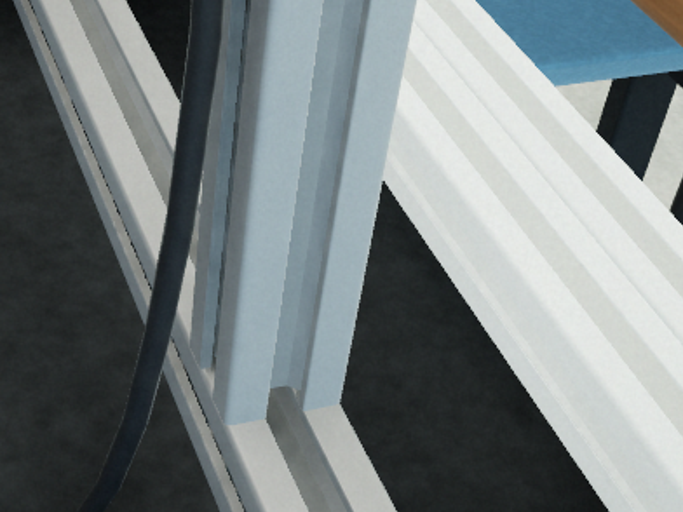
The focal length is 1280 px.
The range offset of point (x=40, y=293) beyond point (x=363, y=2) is 11 centimeters.
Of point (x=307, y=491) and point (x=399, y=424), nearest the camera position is point (x=307, y=491).
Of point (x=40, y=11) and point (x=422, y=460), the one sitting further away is point (x=40, y=11).
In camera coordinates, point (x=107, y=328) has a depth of 26 centimeters.
